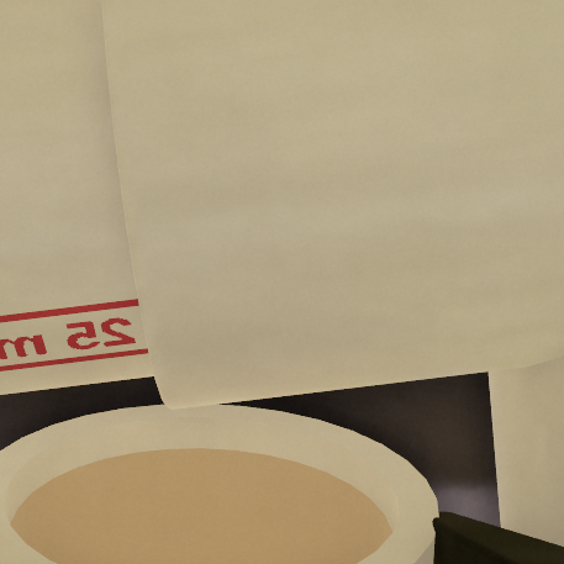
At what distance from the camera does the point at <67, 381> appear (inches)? 4.4 in
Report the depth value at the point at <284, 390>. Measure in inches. 4.3 in
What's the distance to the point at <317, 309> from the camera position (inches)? 4.0 in
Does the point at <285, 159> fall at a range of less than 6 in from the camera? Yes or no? yes
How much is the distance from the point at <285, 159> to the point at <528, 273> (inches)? 0.7 in
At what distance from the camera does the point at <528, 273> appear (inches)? 4.0 in
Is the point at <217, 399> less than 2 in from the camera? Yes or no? no
